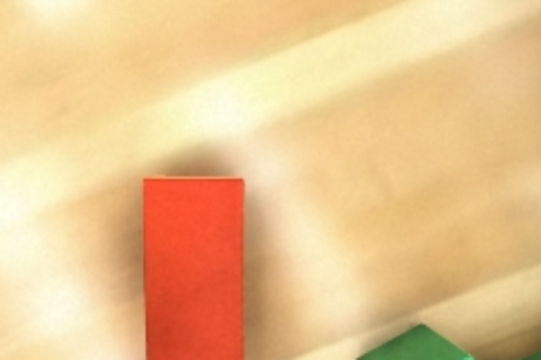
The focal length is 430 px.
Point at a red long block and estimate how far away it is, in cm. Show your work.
Location: (206, 336)
Opposite edges: (145, 351), (242, 351)
Apparent span = 242 - 145 = 97 px
Physical span ≈ 3.6 cm
Distance = focal length × physical span / apparent span = 430 × 3.6 / 97 = 16.0 cm
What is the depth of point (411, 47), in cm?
18.9
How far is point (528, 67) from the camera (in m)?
0.191
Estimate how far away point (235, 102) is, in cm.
19.1
